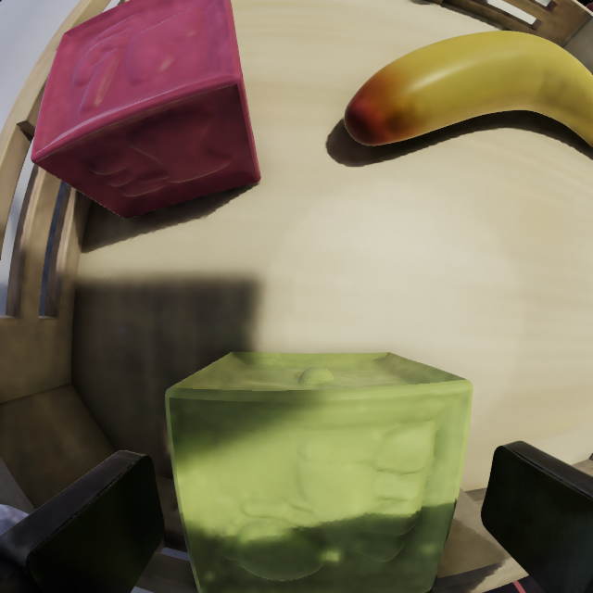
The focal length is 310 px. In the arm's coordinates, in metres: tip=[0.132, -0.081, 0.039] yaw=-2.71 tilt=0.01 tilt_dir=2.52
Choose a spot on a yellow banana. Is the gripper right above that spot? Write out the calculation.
Yellow banana: at (544, 87)
Spot straight below the gripper: (316, 432)
Offset right in the image ≈ 0.096 m
Offset up in the image ≈ 0.130 m
Image right, in the arm's axes = (cos(yaw), sin(yaw)) = (cos(-2.71), sin(-2.71)) = (-0.908, -0.418)
Image up, in the arm's axes = (-sin(yaw), cos(yaw)) = (0.418, -0.908)
Move = offset right × image right + offset up × image up = 0.096 × (-0.908, -0.418) + 0.130 × (0.418, -0.908) = (-0.033, -0.158) m
Target = tip + move = (0.132, -0.081) + (-0.033, -0.158) = (0.099, -0.239) m
Distance to move = √((-0.033)² + (-0.158)²) = 0.161 m
Lined up (within 0.02 m)? 0.161 ≥ 0.02, so no
